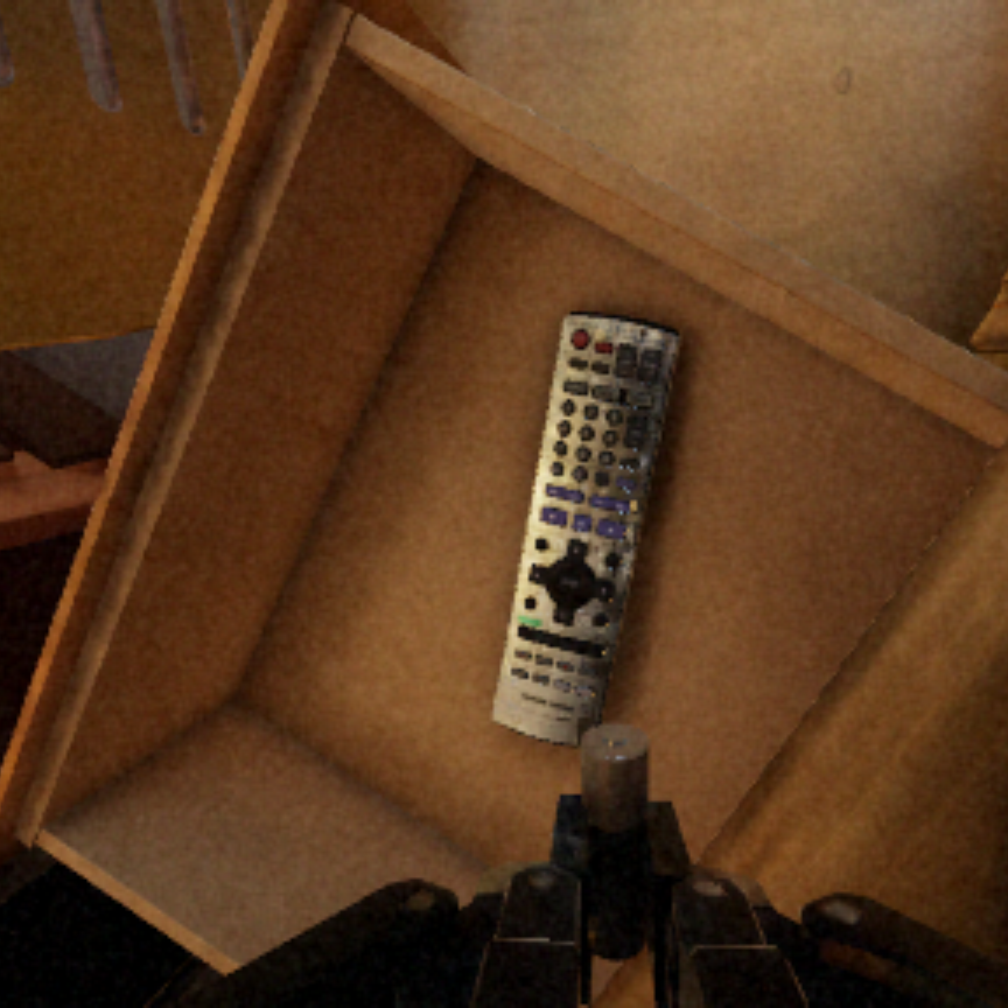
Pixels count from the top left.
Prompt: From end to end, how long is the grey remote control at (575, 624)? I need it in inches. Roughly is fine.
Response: 8 inches, roughly.

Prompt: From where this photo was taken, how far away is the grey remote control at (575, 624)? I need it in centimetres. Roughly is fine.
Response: The depth is 32 centimetres.

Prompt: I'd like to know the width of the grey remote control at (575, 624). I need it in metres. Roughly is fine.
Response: I'd put it at 0.05 metres.

